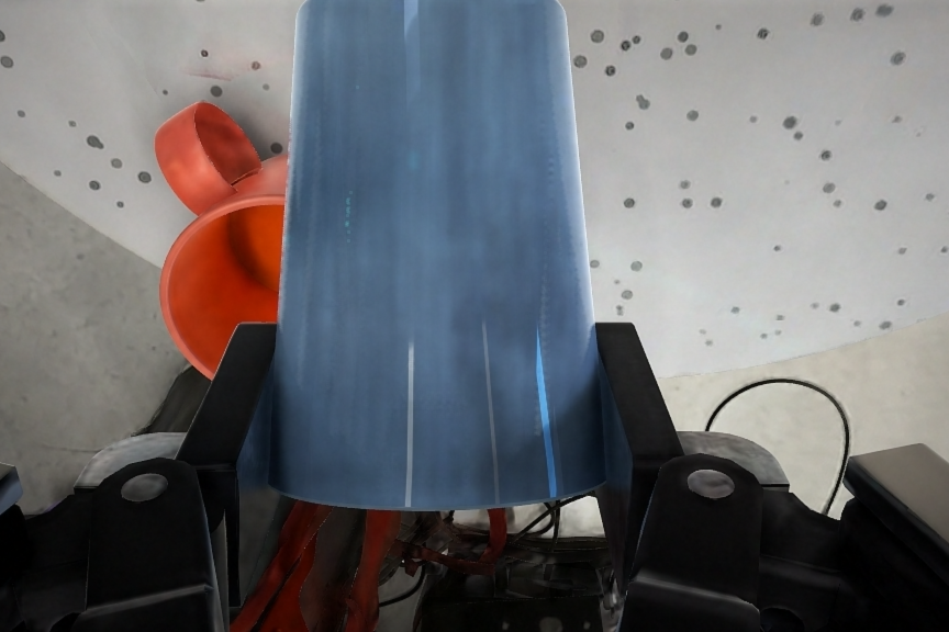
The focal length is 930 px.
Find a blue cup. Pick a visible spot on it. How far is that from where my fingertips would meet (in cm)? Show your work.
Where the fingertips would meet: pixel (440, 362), depth ≈ 14.5 cm
Blue cup: pixel (442, 232), depth ≈ 11.2 cm
Forward = object depth − fingertip depth = 11.2 − 14.5 = -3.3 cm
Right of the fingertips ≈ 0.1 cm
Down from the fingertips ≈ -1.7 cm
Distance = √(forward² + right² + down²) = √((-3.3)² + 0.1² + (-1.7)²) = 3.7 cm
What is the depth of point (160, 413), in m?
0.946
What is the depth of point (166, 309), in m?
0.218
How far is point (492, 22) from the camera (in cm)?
11.6
